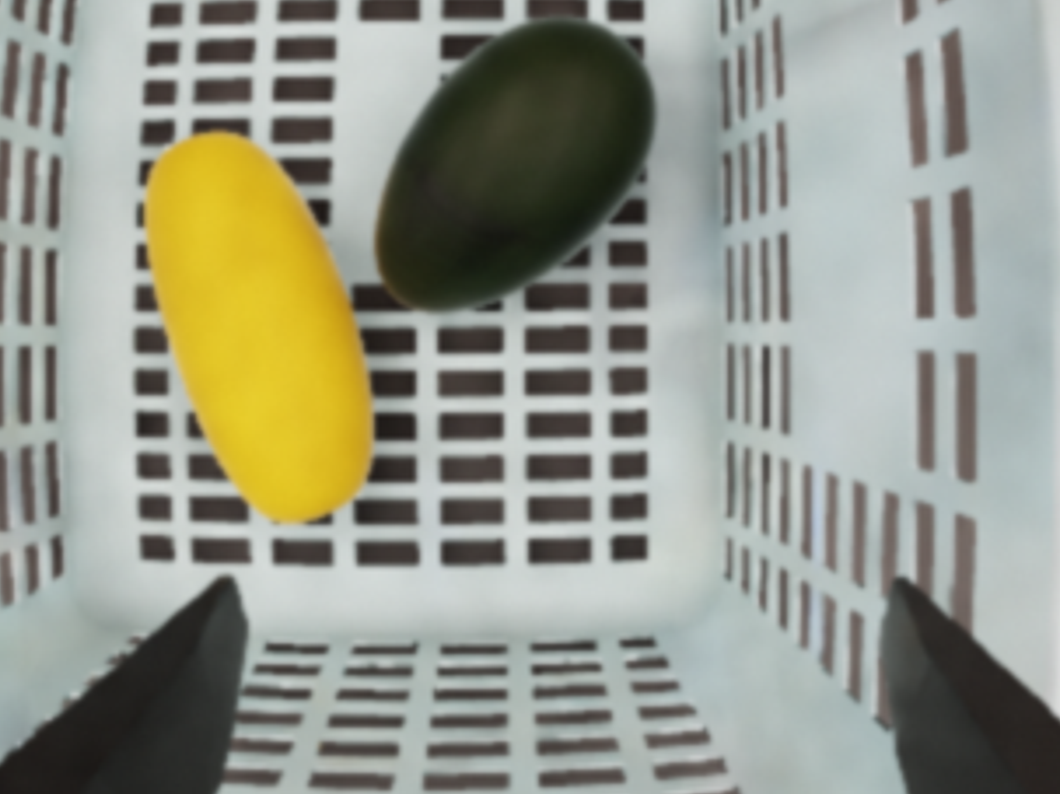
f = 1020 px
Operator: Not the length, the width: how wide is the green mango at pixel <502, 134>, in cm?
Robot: 6.1
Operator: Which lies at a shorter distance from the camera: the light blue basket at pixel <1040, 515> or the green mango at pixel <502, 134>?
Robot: light blue basket
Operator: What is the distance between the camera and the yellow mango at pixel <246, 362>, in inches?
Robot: 10.6
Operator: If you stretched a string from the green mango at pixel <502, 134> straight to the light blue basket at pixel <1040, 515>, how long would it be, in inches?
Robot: 6.7
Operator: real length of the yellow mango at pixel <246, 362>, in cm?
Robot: 11.7
